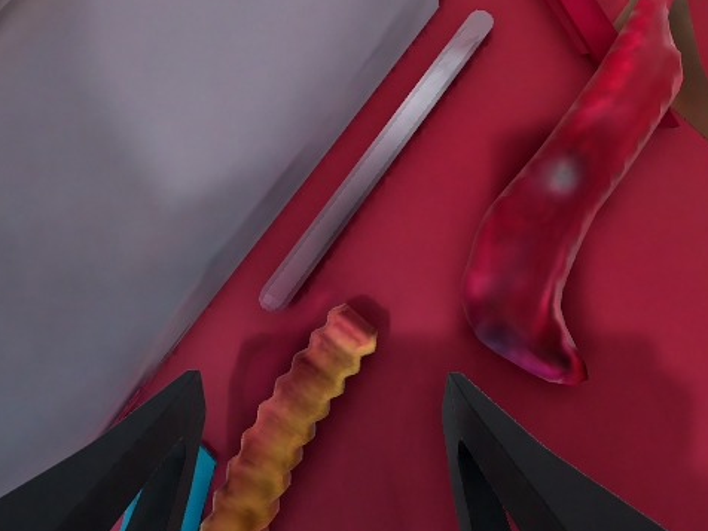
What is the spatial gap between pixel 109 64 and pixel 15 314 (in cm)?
4.5

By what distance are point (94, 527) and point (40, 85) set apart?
0.202 feet

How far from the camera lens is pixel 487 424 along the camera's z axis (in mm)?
83

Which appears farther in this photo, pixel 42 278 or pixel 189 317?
pixel 189 317

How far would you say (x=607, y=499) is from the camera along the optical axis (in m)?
0.06

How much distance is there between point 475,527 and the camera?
0.09 m

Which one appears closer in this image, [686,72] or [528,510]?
[528,510]

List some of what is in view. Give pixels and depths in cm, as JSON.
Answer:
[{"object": "thin whitish rod", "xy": [368, 171], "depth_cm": 12.9}, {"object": "yellow-orange corrugated strip", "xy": [259, 458], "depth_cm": 11.0}]

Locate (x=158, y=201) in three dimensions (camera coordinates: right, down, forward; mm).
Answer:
(-40, -14, 91)

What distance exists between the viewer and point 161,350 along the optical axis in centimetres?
12.0

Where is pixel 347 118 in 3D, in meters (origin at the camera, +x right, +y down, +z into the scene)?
(-0.002, -0.046, 0.136)

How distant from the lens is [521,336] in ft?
0.40

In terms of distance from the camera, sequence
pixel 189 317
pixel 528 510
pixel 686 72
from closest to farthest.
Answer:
pixel 528 510, pixel 189 317, pixel 686 72

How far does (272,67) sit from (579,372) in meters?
0.11

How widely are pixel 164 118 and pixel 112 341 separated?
52mm

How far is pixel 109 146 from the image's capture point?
0.247 feet

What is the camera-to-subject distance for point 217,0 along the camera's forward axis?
0.08 meters

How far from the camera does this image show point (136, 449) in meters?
0.07
